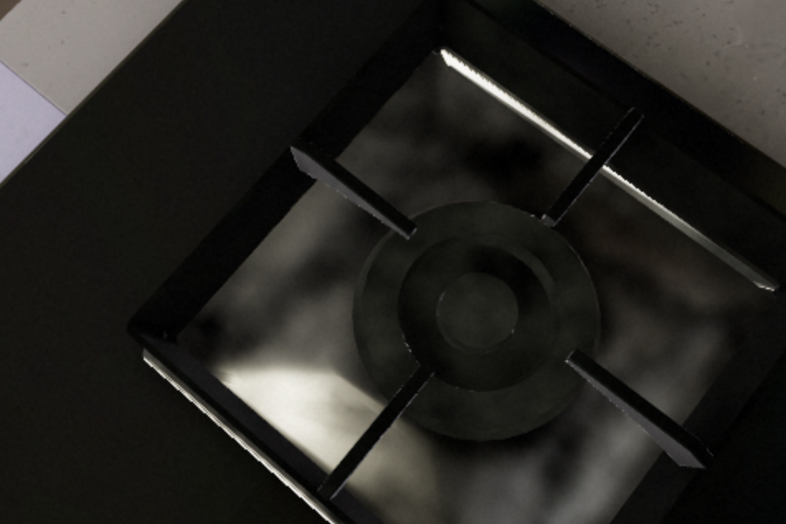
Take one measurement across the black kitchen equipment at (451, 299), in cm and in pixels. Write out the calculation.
Actual size ≈ 21.9 cm
Edge pixels: (269, 168), (700, 479)
Size in the image = √((700 − 269)² + (479 − 168)²) = 531 px
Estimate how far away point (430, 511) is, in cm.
38.7
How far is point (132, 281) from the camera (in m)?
0.43
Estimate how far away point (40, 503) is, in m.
0.40
